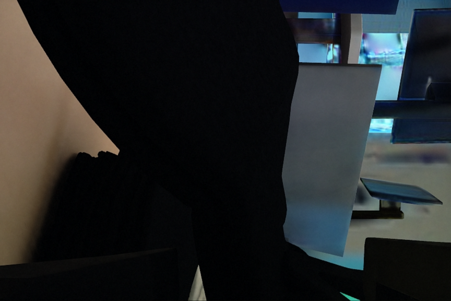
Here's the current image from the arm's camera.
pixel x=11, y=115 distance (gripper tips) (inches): 11.8
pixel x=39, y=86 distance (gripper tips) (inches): 13.1
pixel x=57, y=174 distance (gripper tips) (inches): 13.7
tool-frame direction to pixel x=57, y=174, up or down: down
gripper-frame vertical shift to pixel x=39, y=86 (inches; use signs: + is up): 0.7
